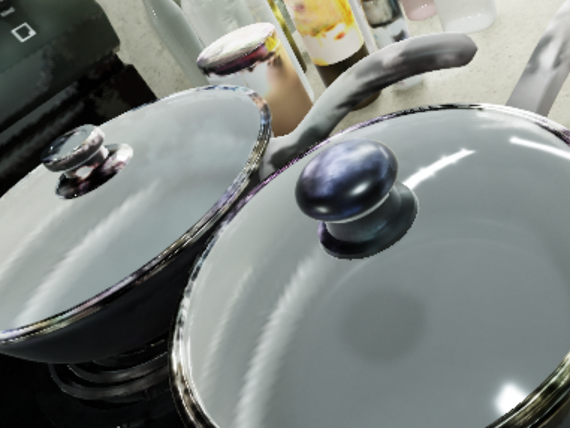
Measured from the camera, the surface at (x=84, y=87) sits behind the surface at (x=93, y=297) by 10.0 inches.
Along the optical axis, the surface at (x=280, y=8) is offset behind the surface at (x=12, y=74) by 13.7 inches.
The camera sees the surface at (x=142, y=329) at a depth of 14.2 inches.
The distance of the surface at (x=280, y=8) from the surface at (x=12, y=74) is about 18.3 inches.
